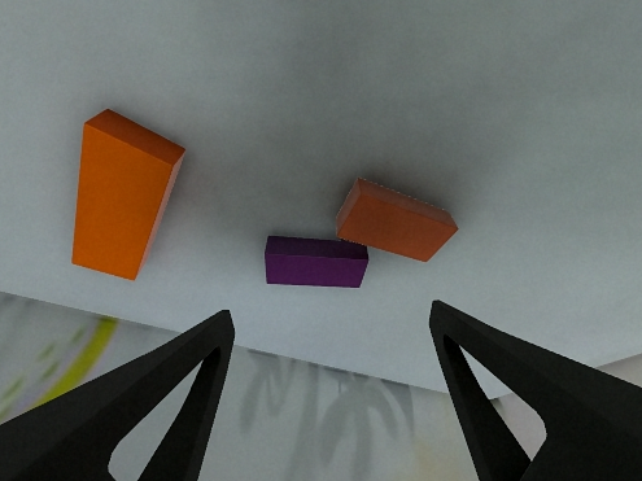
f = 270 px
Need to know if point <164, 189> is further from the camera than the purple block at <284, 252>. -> no
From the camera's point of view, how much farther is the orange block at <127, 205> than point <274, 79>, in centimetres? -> 2.2 cm
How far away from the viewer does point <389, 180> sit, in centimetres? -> 13.0 cm
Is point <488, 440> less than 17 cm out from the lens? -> yes
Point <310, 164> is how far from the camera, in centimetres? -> 12.6 cm
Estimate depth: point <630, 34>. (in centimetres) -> 8.7 cm
